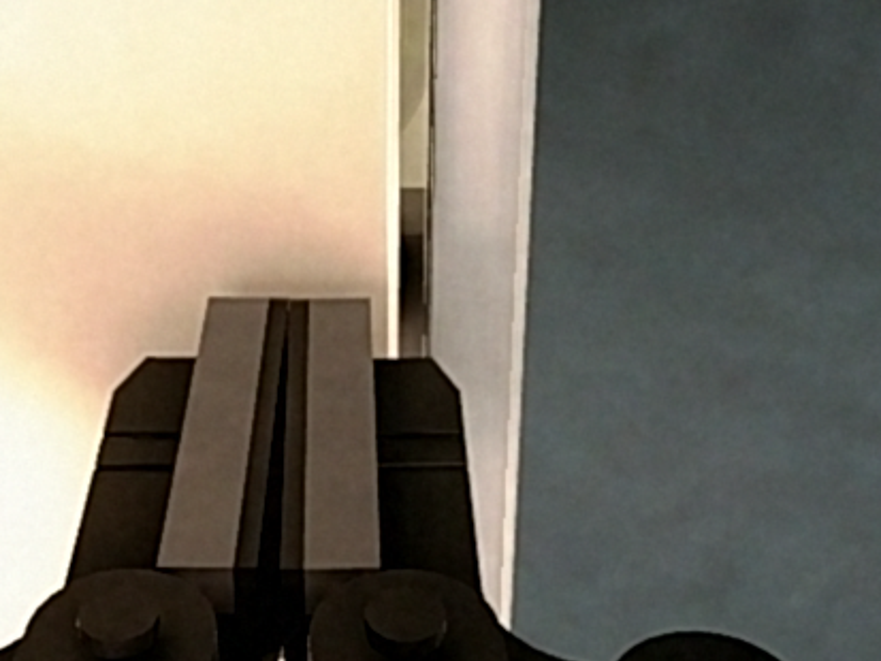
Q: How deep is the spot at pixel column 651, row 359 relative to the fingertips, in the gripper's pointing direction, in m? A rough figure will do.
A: 0.18 meters
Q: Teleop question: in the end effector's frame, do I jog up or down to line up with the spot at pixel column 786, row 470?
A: down
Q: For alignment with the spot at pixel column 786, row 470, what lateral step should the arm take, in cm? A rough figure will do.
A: 9 centimeters to the right
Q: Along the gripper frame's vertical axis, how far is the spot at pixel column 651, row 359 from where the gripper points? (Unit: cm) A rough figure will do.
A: 11 centimeters down
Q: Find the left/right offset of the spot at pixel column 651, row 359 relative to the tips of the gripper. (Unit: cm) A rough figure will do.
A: 6 centimeters to the right
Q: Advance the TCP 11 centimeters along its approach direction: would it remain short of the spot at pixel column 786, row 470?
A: yes
